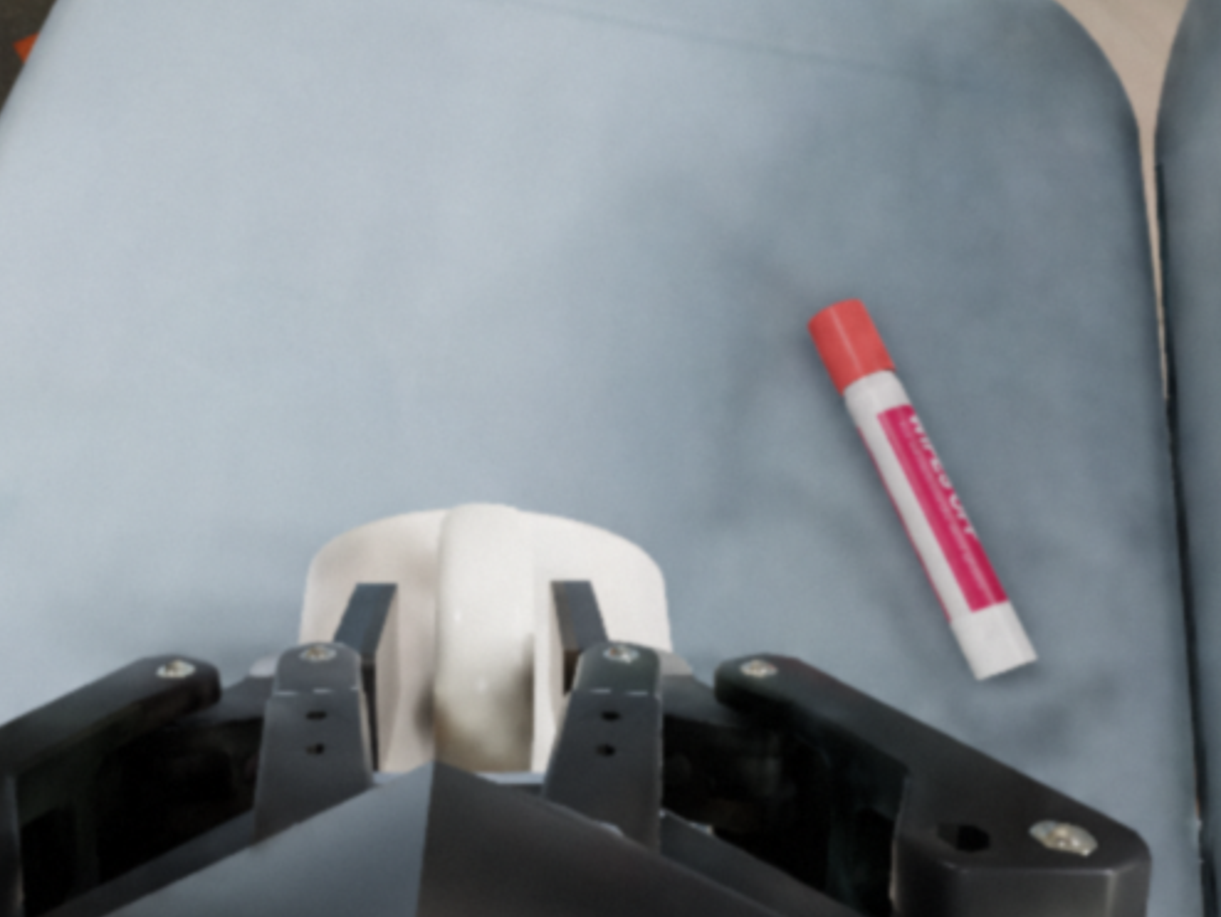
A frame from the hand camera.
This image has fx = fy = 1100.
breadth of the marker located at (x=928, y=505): 16 millimeters
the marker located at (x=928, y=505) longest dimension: 90 millimeters
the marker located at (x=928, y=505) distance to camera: 313 millimeters
